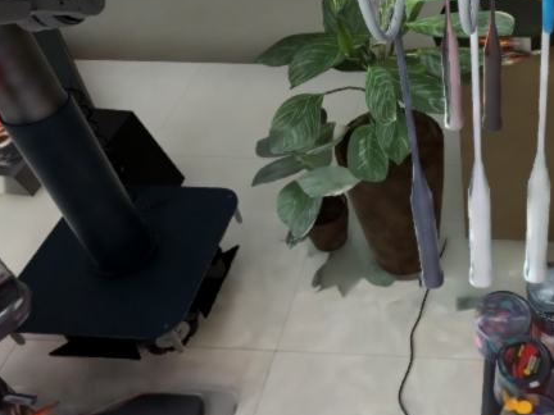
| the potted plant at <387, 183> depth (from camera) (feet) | 5.8 |
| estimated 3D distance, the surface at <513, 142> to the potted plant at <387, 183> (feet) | 1.3 |
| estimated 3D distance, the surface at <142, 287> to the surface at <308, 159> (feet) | 1.8 |
